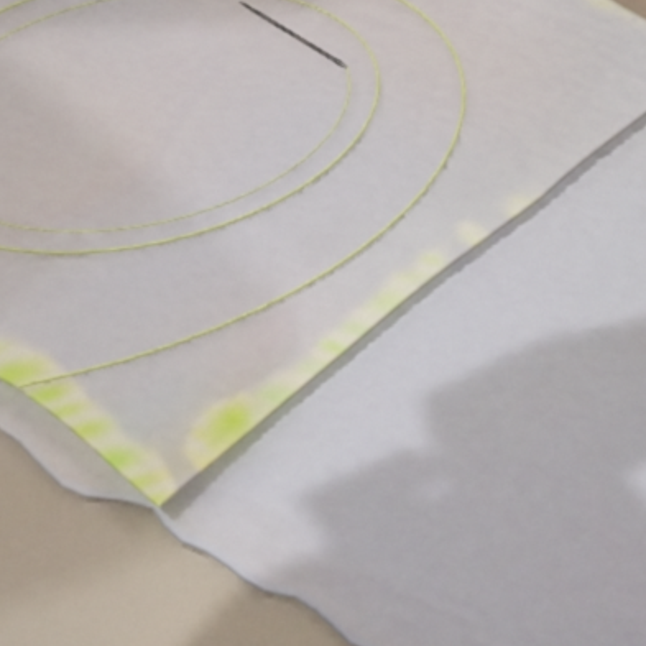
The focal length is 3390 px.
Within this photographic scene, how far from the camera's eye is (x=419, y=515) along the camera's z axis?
466 millimetres

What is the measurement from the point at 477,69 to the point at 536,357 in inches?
3.15

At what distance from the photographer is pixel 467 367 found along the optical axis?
0.493 metres

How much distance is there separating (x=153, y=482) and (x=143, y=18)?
132mm

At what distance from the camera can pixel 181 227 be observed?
0.530 m

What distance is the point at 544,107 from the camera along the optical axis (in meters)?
0.544

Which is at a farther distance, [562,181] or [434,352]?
[562,181]

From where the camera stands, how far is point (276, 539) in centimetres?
46.7

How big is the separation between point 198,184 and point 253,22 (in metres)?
0.051

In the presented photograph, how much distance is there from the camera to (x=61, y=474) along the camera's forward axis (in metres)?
0.488

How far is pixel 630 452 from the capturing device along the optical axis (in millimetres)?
471

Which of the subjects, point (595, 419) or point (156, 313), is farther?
point (156, 313)

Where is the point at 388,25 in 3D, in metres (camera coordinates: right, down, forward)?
(0.011, -0.050, 0.573)

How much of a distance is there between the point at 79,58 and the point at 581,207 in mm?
102

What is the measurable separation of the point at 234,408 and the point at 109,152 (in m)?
0.078

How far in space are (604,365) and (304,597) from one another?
0.201ft

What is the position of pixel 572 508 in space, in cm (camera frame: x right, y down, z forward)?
(3.4, 2.5, 46.2)

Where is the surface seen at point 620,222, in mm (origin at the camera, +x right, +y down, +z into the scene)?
(46, -15, 518)

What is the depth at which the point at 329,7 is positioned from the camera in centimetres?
58.1

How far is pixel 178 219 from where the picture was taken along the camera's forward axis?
532mm
